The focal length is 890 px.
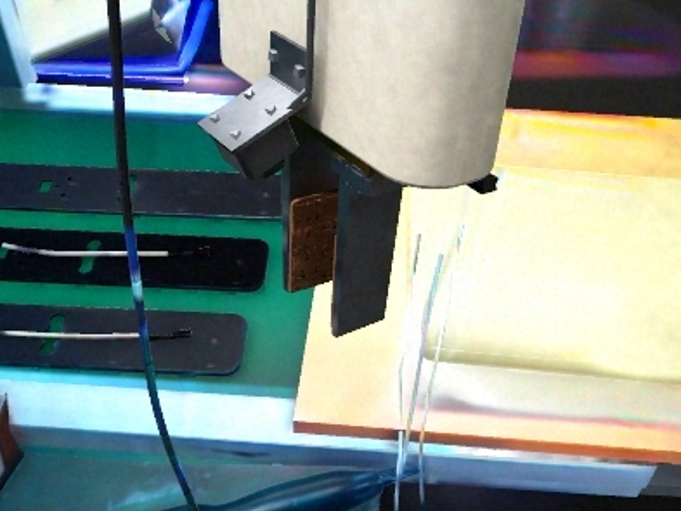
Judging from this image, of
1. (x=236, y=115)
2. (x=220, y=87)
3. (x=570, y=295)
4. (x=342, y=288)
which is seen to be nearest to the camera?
(x=236, y=115)

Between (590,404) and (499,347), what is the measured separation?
0.09m

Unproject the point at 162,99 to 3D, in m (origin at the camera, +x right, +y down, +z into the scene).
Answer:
(-0.222, -0.194, 1.108)

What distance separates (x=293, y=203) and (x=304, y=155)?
0.02 metres

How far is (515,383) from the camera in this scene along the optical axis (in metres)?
0.78

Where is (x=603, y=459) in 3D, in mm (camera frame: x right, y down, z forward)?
(228, 177, 759)

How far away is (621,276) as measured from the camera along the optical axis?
2.763 feet

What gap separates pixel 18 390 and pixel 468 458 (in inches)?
15.89

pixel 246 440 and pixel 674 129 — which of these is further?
pixel 674 129

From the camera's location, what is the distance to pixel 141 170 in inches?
40.22

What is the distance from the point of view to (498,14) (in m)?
0.27

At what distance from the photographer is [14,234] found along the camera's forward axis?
0.95 m

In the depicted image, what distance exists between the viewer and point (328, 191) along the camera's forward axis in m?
0.39

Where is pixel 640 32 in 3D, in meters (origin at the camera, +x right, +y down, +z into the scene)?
(0.442, -0.330, 1.297)

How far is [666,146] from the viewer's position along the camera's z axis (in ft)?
3.29

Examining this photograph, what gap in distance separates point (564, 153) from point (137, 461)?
56.5 cm

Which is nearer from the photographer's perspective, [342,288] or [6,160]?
[342,288]

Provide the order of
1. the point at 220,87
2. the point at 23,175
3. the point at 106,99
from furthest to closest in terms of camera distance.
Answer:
the point at 220,87 → the point at 106,99 → the point at 23,175

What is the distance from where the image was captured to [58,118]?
1093 mm

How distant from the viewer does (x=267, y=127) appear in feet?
1.04

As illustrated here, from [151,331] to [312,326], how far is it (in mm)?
160

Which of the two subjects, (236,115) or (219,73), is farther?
(219,73)

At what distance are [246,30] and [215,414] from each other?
49.3 cm
